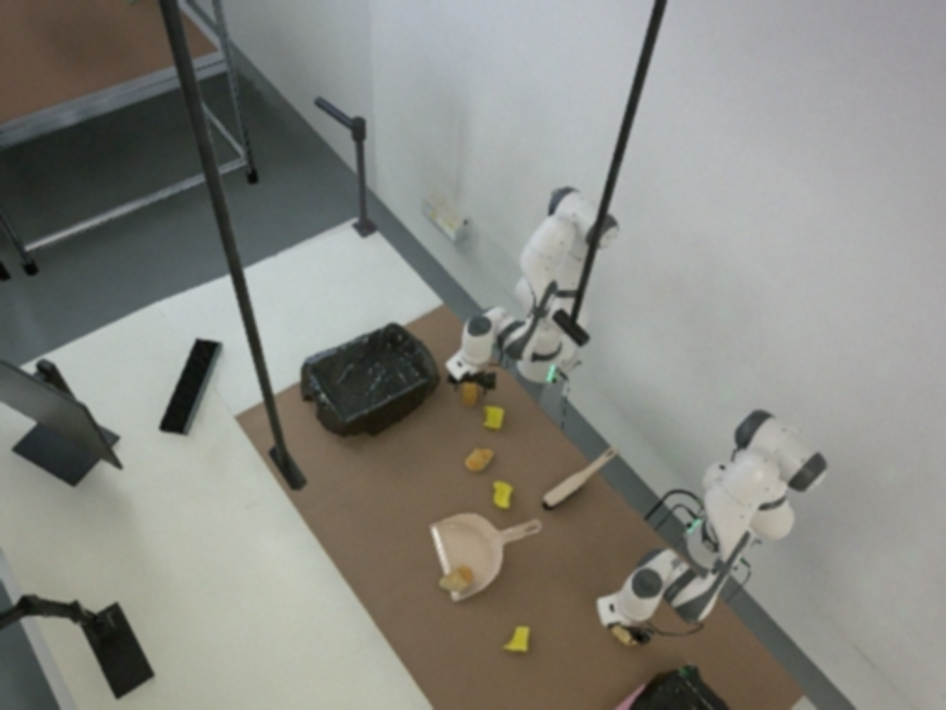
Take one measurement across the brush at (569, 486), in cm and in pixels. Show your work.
Real size: about 28.1 cm
Opposite edges: (543, 506), (618, 452)
Size in the image = sqrt((618 - 543)^2 + (506 - 452)^2) = 92 px
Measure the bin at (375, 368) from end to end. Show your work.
Real size: about 40.1 cm
Opposite edges: (316, 406), (433, 358)
Size in the image = sqrt((433 - 316)^2 + (406 - 358)^2) = 126 px
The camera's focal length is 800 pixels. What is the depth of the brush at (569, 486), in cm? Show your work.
Distance from the camera = focal length * real size / size in the image = 800 * 28.1 / 92 = 244.3 cm
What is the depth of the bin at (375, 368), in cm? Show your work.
Distance from the camera = focal length * real size / size in the image = 800 * 40.1 / 126 = 254.6 cm
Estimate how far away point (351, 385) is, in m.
2.464
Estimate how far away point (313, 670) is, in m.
2.053
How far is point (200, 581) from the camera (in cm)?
216.5
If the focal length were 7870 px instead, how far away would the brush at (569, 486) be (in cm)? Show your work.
Distance from the camera = focal length * real size / size in the image = 7870 * 28.1 / 92 = 2403.8 cm
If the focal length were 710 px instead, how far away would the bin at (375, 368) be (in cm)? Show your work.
Distance from the camera = focal length * real size / size in the image = 710 * 40.1 / 126 = 226.0 cm
